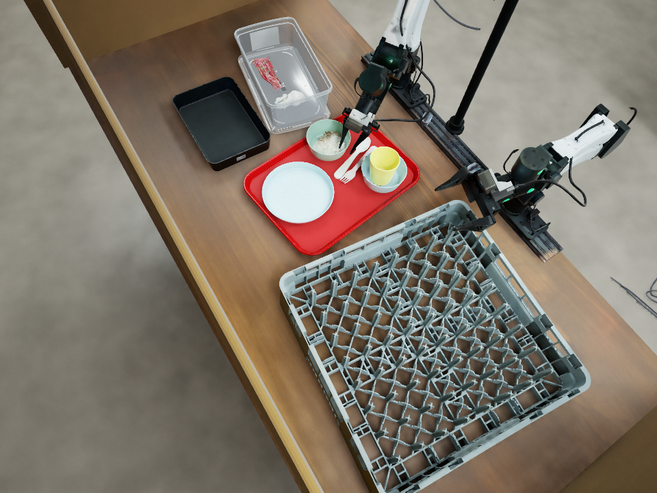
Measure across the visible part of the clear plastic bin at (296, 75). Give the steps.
Physical size ≈ 19.0 cm
Edge pixels: (254, 83), (314, 54)
Size in pixels = √((314 − 254)² + (83 − 54)²) = 67 px
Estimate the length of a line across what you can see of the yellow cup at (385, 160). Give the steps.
Physical size ≈ 9.9 cm
Edge pixels: (385, 146), (385, 184)
Size in pixels = 184 − 146 = 38 px
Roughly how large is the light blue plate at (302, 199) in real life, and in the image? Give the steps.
Physical size ≈ 18.6 cm
Edge pixels: (262, 192), (333, 192)
Size in pixels = 333 − 262 = 71 px
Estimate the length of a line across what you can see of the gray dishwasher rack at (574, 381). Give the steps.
Physical size ≈ 50.4 cm
Edge pixels: (381, 231), (487, 449)
Size in pixels = √((487 − 381)² + (449 − 231)²) = 242 px
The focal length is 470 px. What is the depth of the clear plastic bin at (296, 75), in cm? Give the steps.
Distance = focal length × physical size / size in pixels = 470 × 19.0 / 67 = 133.3 cm
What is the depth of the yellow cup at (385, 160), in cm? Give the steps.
Distance = focal length × physical size / size in pixels = 470 × 9.9 / 38 = 122.4 cm
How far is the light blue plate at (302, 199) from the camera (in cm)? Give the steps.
Distance = focal length × physical size / size in pixels = 470 × 18.6 / 71 = 123.1 cm
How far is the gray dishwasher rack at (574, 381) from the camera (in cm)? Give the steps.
Distance = focal length × physical size / size in pixels = 470 × 50.4 / 242 = 97.9 cm
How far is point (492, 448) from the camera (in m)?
0.978
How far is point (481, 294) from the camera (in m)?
1.095
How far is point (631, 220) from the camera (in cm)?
215.8
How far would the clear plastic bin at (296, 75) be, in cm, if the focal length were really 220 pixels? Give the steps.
Distance = focal length × physical size / size in pixels = 220 × 19.0 / 67 = 62.4 cm
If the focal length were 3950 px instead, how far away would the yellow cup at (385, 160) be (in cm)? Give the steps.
Distance = focal length × physical size / size in pixels = 3950 × 9.9 / 38 = 1029.1 cm
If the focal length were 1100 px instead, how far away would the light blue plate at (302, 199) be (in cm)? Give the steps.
Distance = focal length × physical size / size in pixels = 1100 × 18.6 / 71 = 288.2 cm
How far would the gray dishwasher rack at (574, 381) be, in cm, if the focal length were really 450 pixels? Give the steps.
Distance = focal length × physical size / size in pixels = 450 × 50.4 / 242 = 93.7 cm
